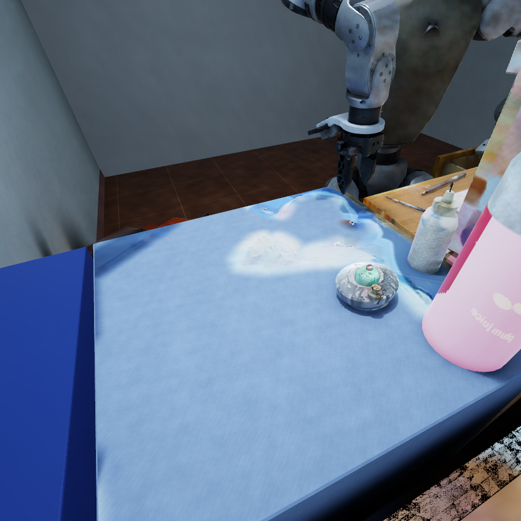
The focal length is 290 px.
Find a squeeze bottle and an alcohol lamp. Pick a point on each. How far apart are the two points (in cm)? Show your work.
Squeeze bottle: pixel (431, 249), depth ~ 38.3 cm
Alcohol lamp: pixel (357, 293), depth ~ 34.7 cm
Difference in the image plane ~ 12.0 cm
Depth difference = 38.3 - 34.7 = 3.6 cm
Total distance = sqrt(difference in the image plane**2 + depth difference**2) = sqrt(12.0**2 + 3.6**2) = 12.5 cm
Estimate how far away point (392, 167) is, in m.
0.796
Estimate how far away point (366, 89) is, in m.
0.401
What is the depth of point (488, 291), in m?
0.246
